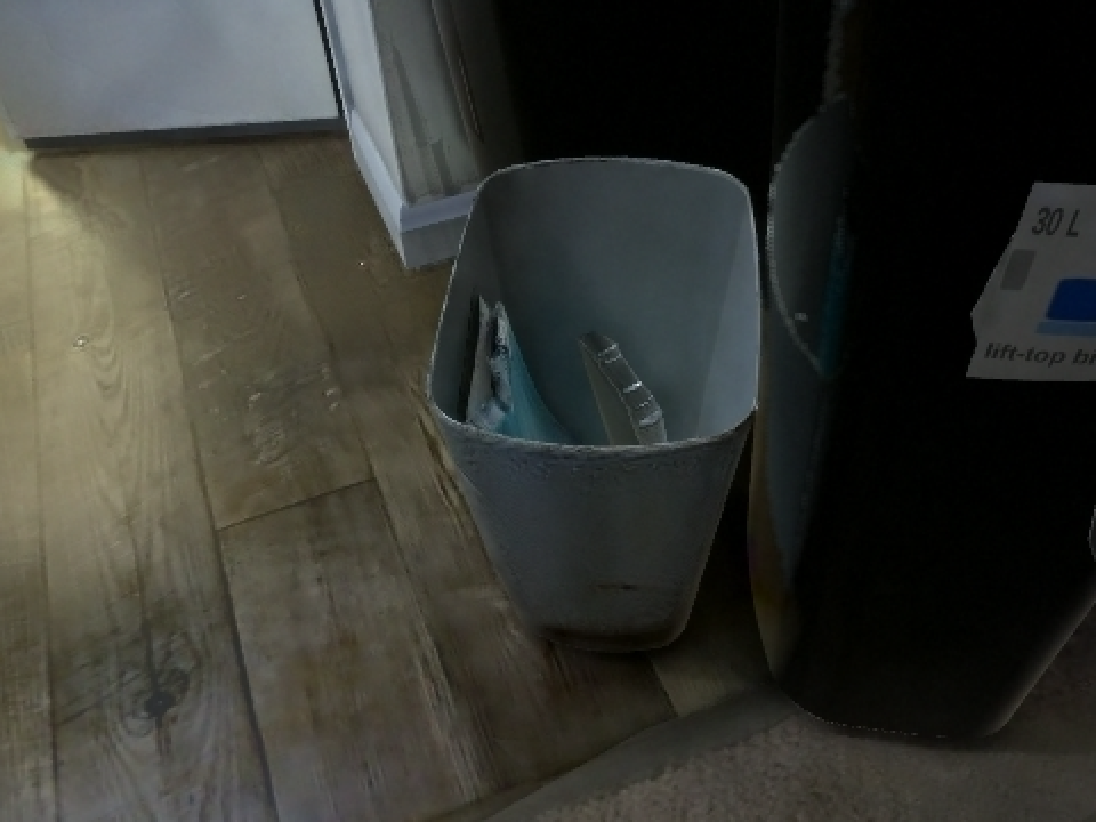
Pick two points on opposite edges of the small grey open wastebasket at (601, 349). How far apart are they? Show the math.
Actual size ≈ 37.3 cm
Edges: (538, 634), (644, 157)
Apparent size = sqrt((644 - 538)^2 + (634 - 157)^2) = 489 px
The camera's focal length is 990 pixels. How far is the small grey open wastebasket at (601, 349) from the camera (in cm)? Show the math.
Distance from the camera = focal length * actual size / apparent size = 990 * 37.3 / 489 = 75.5 cm
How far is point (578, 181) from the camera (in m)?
0.75
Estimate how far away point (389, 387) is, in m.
1.02
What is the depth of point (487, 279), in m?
0.75
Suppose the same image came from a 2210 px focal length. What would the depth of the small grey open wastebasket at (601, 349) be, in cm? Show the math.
Distance from the camera = focal length * actual size / apparent size = 2210 * 37.3 / 489 = 168.6 cm
